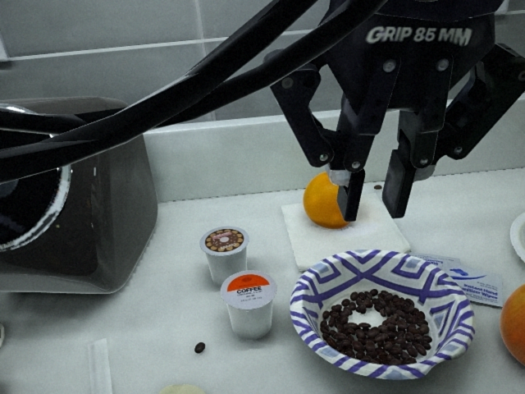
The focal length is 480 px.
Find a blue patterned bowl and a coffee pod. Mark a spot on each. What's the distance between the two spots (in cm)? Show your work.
Blue patterned bowl: pixel (445, 321), depth ≈ 41.1 cm
Coffee pod: pixel (246, 290), depth ≈ 42.1 cm
Difference across the image ≈ 17.2 cm
Depth difference = 42.1 - 41.1 = 1.0 cm
Straight-line distance = √(difference across the image² + depth difference²) = √(17.2² + 1.0²) = 17.2 cm
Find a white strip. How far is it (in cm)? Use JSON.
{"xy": [96, 353], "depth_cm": 43.3}
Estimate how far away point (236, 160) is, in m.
0.626
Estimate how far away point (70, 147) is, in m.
0.086
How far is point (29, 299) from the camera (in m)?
0.507
